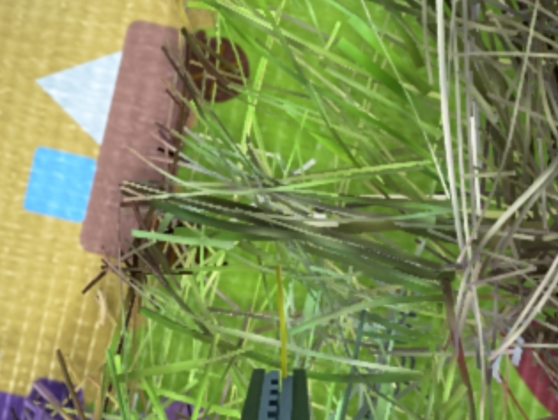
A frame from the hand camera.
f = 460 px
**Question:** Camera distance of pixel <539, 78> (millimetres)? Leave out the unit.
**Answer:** 204

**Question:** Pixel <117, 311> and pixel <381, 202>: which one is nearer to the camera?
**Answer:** pixel <381, 202>

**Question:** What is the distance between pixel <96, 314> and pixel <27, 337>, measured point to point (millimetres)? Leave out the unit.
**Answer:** 42

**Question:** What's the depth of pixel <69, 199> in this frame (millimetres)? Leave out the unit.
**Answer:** 275

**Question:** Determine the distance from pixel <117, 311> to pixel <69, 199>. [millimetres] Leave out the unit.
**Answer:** 70

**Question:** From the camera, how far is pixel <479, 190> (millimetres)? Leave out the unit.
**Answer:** 241

